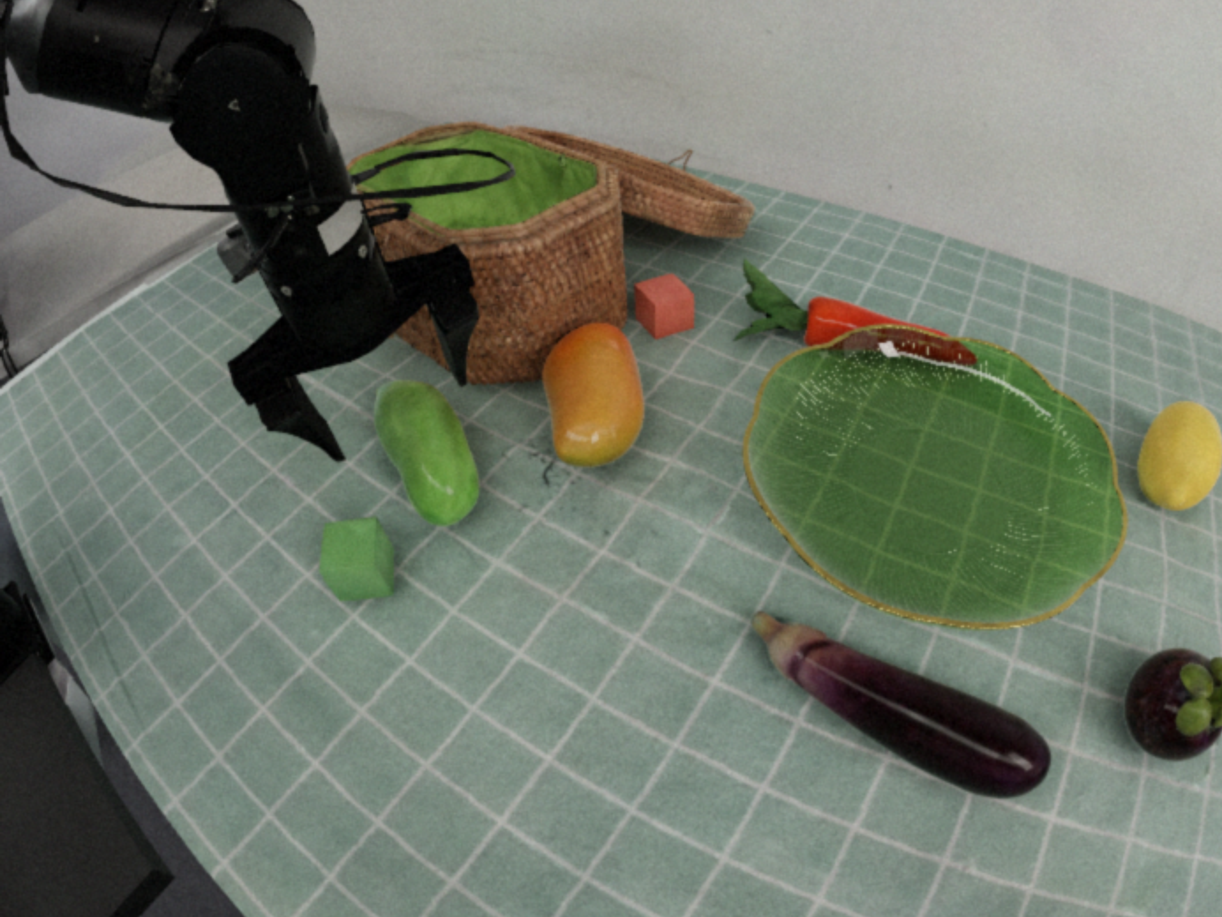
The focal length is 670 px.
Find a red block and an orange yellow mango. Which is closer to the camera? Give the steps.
Red block: pixel (670, 315), depth: about 51.9 cm
Orange yellow mango: pixel (578, 393), depth: about 40.6 cm
Comparison: 40.6 < 51.9
Answer: orange yellow mango
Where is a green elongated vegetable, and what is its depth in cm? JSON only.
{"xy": [419, 421], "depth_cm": 38.9}
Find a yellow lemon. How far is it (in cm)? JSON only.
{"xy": [1166, 463], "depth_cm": 35.9}
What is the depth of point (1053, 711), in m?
0.284
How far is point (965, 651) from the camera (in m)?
0.317
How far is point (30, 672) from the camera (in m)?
0.254
